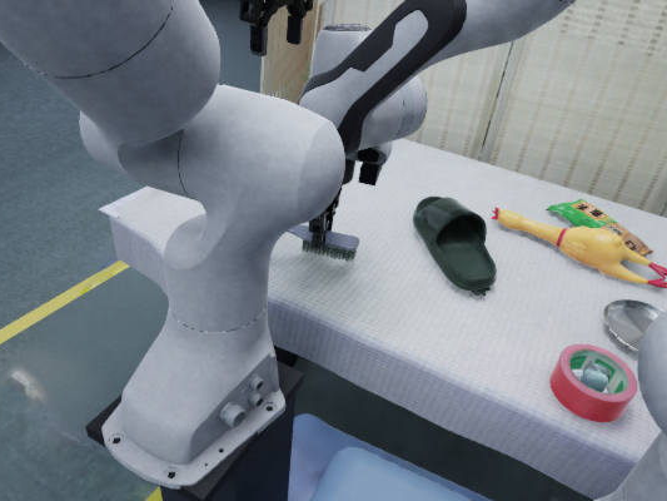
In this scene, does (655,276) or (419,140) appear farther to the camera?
(419,140)

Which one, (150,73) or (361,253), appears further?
(361,253)

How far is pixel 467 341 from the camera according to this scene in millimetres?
817

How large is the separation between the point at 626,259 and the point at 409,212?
0.421 metres

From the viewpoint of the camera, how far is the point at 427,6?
1.667 feet

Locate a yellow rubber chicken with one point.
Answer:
[580,244]

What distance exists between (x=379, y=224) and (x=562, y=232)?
1.151 ft

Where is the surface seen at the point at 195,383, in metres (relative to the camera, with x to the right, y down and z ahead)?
(-0.148, 0.143, 0.583)

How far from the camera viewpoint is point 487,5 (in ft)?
1.621

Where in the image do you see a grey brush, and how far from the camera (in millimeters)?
(349,244), 893 millimeters

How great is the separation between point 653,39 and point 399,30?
942mm

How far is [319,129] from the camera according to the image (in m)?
0.451

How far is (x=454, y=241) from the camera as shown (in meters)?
1.003

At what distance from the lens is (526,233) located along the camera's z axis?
42.51 inches

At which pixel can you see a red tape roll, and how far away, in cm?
[608, 410], 69.7 cm

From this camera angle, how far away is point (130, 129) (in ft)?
1.209

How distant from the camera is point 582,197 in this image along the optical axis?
1226mm

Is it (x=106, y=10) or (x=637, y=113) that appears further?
(x=637, y=113)

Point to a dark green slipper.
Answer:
(462, 262)

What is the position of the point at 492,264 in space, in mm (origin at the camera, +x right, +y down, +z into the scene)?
(278, 25, 933)

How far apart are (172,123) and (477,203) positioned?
896mm
